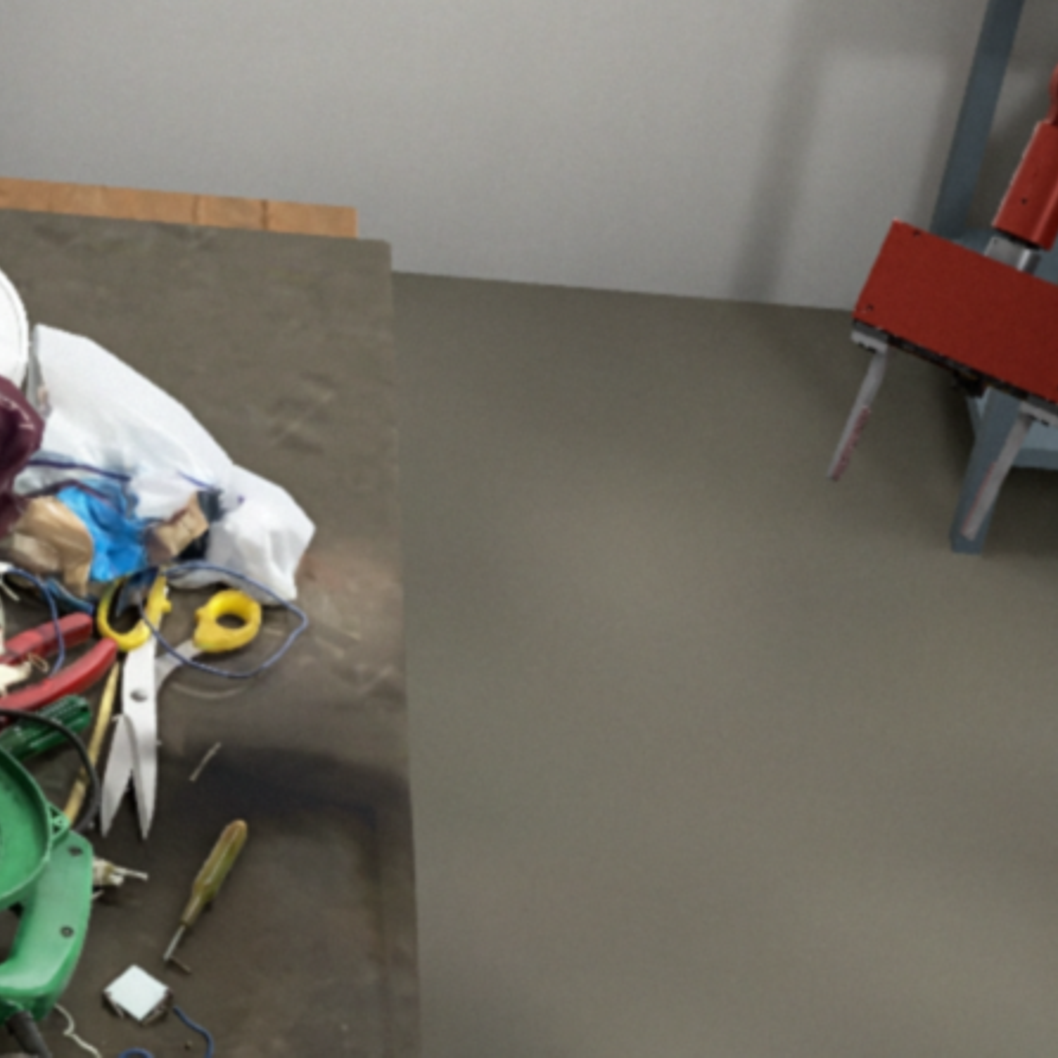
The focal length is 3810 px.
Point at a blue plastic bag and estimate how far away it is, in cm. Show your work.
Position in the image: (100, 511)
Edges: (90, 479), (140, 599)
Size in pixels = √((140 − 90)² + (599 − 479)²) = 130 px
True size ≈ 9.8 cm
Depth = focal length × true size ÷ size in pixels = 3810 × 9.8 ÷ 130 = 287.2 cm
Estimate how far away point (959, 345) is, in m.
2.601
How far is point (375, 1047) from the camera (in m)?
2.432
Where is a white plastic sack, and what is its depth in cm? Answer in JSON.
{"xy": [98, 418], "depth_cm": 279.0}
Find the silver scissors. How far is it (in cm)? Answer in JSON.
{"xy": [136, 753], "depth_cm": 262.7}
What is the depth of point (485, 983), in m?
3.525
